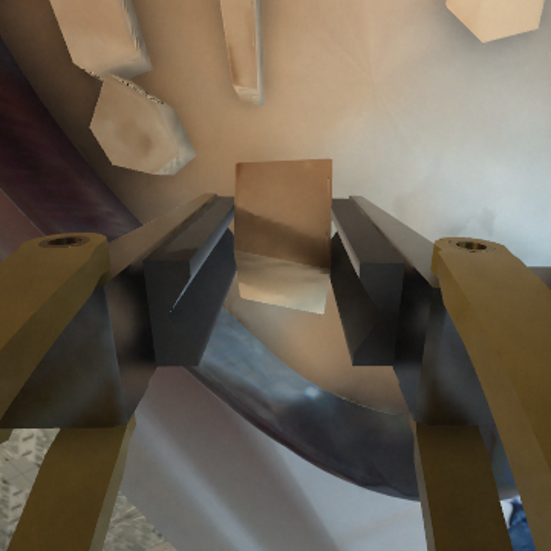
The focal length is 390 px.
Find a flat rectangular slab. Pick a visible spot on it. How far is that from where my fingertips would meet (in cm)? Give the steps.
Where the fingertips would meet: at (283, 227), depth: about 12.9 cm
Flat rectangular slab: at (271, 274), depth: about 11.8 cm
Ahead = object depth - fingertip depth = 11.8 - 12.9 = -1.1 cm
Right of the fingertips: about -0.3 cm
Down from the fingertips: about 1.6 cm
Distance = sqrt(ahead^2 + right^2 + down^2) = sqrt((-1.1)^2 + (-0.3)^2 + 1.6^2) = 2.0 cm
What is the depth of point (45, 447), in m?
1.354
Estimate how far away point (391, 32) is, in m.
0.154
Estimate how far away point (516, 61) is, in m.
0.162
